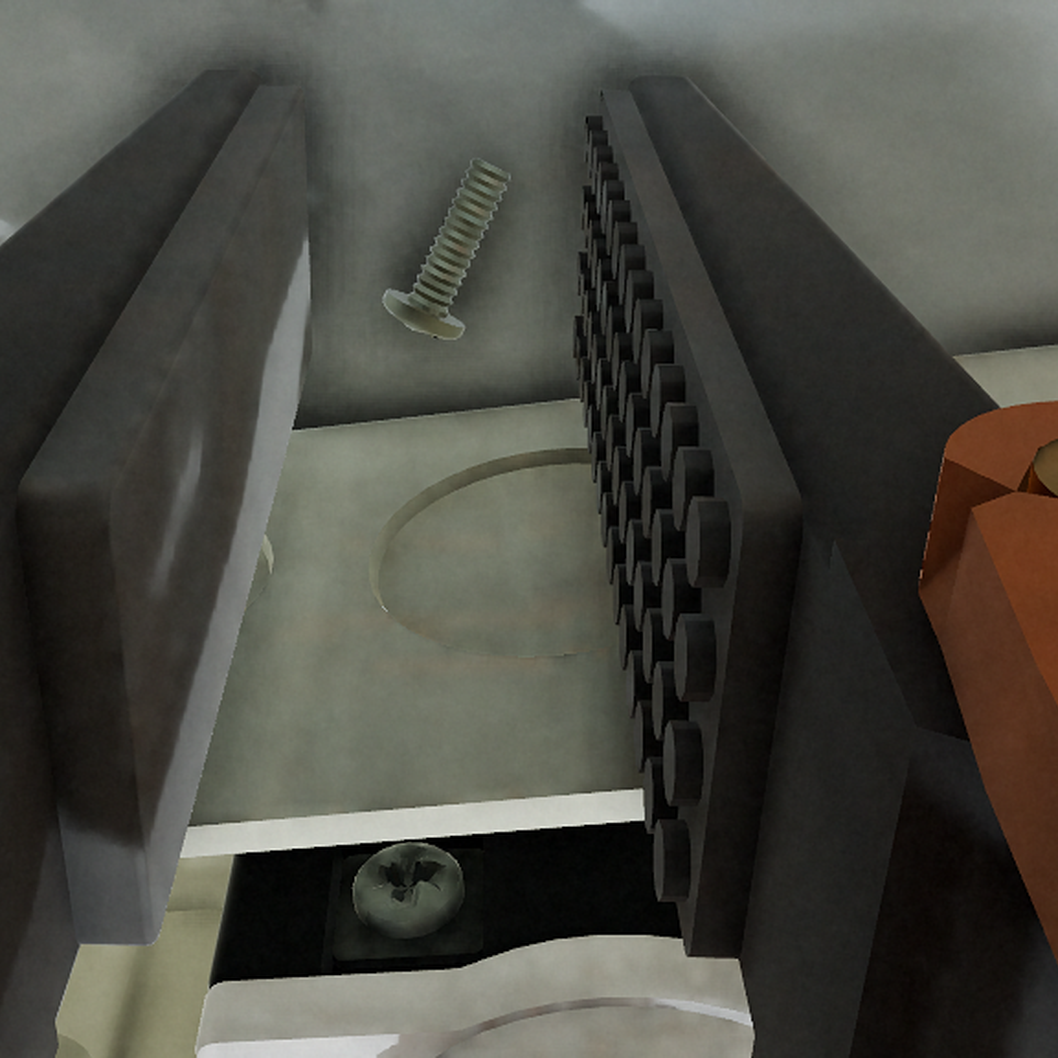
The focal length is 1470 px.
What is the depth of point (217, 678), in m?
0.07
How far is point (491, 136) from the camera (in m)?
0.11
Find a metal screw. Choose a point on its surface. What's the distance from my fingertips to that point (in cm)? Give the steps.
Where the fingertips would meet: at (442, 235), depth ≈ 10.5 cm
Metal screw: at (456, 230), depth ≈ 11.2 cm
Ahead = object depth - fingertip depth = 11.2 - 10.5 = 0.7 cm
Right of the fingertips ≈ 0.1 cm
Down from the fingertips ≈ -0.2 cm
Distance = sqrt(ahead^2 + right^2 + down^2) = sqrt(0.7^2 + 0.1^2 + (-0.2)^2) = 0.7 cm
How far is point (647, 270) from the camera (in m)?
0.07
